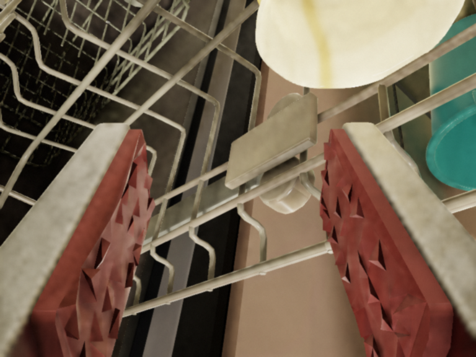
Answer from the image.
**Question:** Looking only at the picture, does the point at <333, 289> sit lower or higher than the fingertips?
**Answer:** lower

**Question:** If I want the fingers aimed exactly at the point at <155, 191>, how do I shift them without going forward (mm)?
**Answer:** 65 to the left, 149 down

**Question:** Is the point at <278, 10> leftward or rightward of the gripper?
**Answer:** right

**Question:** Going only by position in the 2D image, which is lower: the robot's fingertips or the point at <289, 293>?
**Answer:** the point at <289, 293>

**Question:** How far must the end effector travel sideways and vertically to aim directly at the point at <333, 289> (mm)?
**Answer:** 100 to the right, 267 down

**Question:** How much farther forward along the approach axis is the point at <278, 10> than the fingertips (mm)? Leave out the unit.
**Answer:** 109

